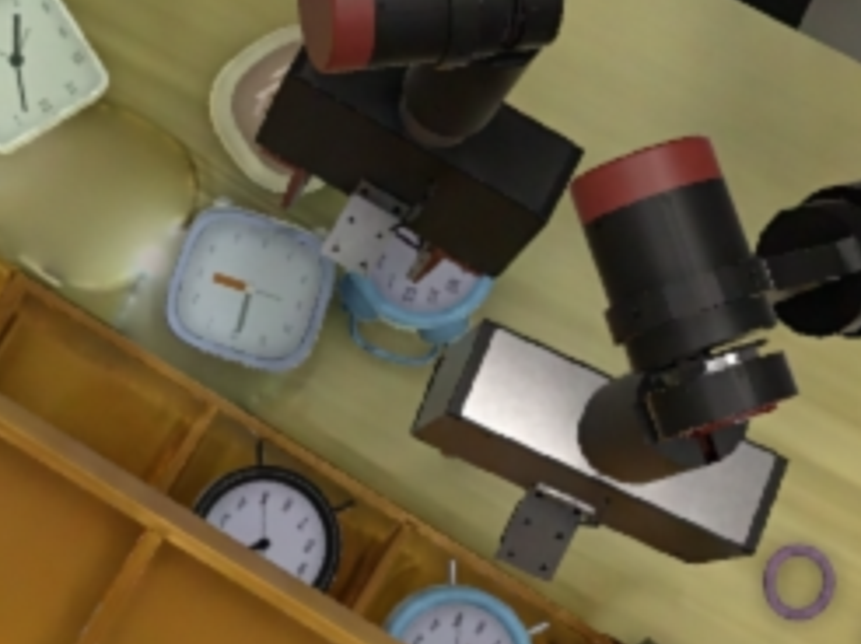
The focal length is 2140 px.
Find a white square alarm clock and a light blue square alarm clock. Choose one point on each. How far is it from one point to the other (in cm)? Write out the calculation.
White square alarm clock: at (29, 89), depth ≈ 123.8 cm
Light blue square alarm clock: at (253, 264), depth ≈ 122.8 cm
Gap in the image plane ≈ 16.4 cm
Depth gap = 123.8 - 122.8 = 1.0 cm
Straight-line distance = sqrt(gap in the image plane^2 + depth gap^2) = sqrt(16.4^2 + 1.0^2) = 16.4 cm
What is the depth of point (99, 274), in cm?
125.2
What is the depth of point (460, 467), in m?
1.251
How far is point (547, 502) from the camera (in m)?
0.946
